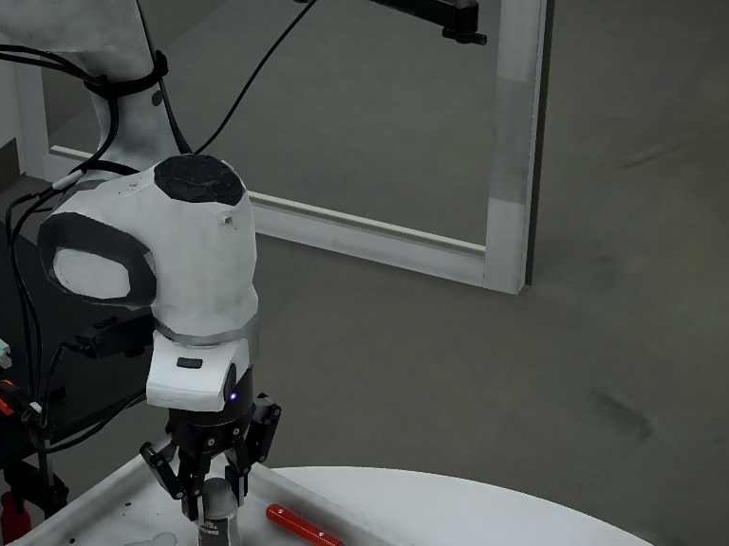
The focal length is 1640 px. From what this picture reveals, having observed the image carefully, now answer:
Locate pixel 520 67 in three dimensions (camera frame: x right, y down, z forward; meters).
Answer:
(0.283, -0.373, 2.974)

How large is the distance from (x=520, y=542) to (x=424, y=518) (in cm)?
9.5

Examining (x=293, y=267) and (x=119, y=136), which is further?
(x=293, y=267)

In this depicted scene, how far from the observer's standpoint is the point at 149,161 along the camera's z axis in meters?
1.388

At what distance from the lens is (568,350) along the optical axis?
3.079 m

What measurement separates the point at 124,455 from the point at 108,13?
1.651 metres

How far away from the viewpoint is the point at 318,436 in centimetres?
284.7

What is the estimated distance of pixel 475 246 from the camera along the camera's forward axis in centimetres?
325.2

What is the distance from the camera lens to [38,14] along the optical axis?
1208 mm

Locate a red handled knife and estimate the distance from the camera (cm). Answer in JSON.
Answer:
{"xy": [296, 524], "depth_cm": 153.9}

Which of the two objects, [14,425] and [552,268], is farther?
[552,268]

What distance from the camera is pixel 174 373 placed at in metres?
1.331

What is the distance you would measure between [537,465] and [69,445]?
149.2cm

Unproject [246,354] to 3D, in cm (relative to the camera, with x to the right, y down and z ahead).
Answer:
(-9.8, 6.8, 136.4)

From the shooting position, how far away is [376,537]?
1508mm

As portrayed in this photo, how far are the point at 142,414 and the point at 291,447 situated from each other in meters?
0.280

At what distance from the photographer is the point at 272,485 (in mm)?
1572
